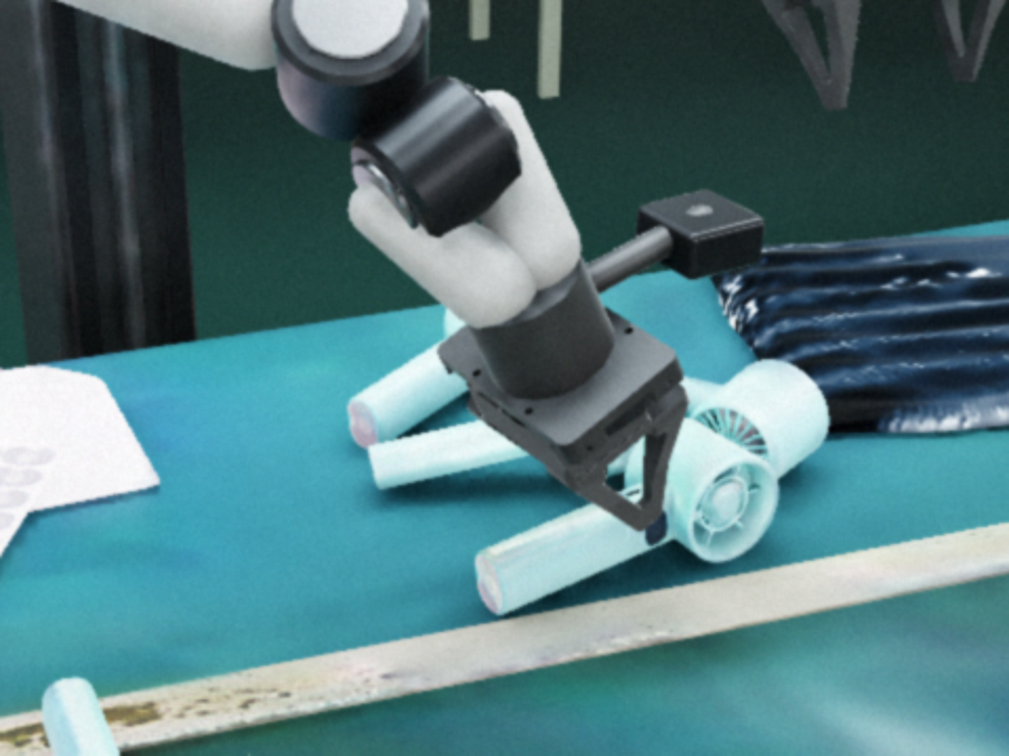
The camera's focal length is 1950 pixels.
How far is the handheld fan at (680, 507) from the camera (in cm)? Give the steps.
True size ~ 12.2 cm
Endpoints: (540, 598), (756, 458)
Size in the image = sqrt((756 - 540)**2 + (598 - 458)**2) = 257 px
Depth = focal length * true size / size in the image = 1950 * 12.2 / 257 = 92.6 cm
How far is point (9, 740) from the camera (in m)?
0.814
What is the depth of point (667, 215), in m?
0.856
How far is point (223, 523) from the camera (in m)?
0.968
